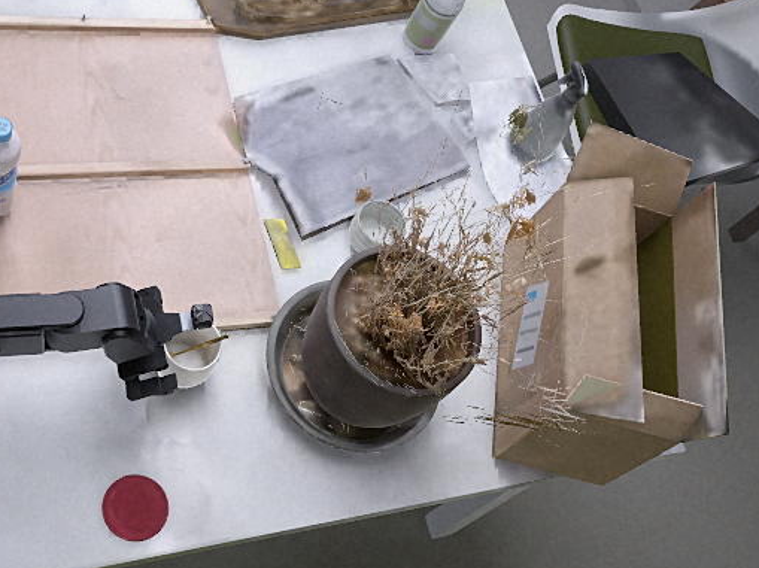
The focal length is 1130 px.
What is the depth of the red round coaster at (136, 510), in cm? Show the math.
True size ≈ 9.0 cm
Edge pixels: (111, 484), (159, 532)
Apparent size = sqrt((159 - 111)^2 + (532 - 484)^2) = 68 px
Distance from the camera = focal length * true size / apparent size = 1130 * 9.0 / 68 = 149.6 cm
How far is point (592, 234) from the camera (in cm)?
165.8
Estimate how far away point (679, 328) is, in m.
1.65
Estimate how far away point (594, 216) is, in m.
1.68
